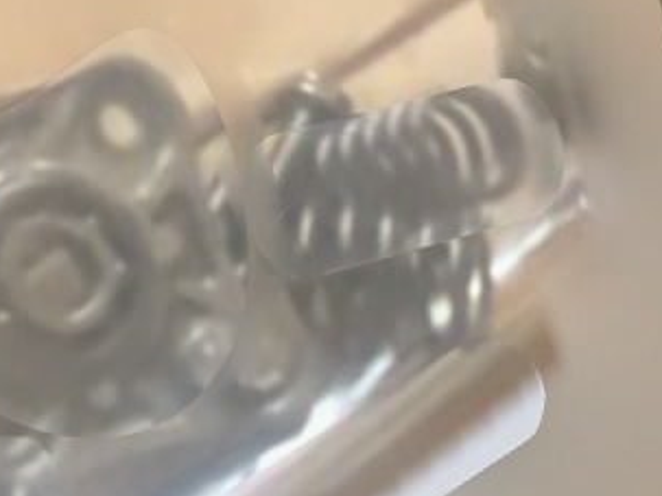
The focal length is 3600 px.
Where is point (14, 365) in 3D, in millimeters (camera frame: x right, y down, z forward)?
(-48, 18, 540)

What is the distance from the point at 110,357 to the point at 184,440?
2.0 cm

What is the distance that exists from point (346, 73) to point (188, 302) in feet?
0.201

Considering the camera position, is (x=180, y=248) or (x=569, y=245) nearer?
(x=180, y=248)

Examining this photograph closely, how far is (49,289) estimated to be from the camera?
547 millimetres

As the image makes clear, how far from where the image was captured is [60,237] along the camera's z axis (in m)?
0.551

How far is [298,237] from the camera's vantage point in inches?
22.48

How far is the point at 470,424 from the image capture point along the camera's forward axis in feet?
1.874

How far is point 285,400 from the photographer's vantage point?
57.4 cm

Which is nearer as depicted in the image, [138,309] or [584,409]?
[138,309]

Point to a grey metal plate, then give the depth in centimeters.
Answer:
[60,311], 54.7 centimeters

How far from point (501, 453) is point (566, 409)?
0.102 feet

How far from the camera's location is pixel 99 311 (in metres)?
0.551

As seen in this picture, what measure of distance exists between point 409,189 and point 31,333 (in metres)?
0.068

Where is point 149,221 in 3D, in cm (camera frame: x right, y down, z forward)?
(-2.8, -0.4, 56.2)

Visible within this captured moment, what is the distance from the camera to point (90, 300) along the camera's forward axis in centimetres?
55.1

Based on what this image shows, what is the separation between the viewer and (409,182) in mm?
572
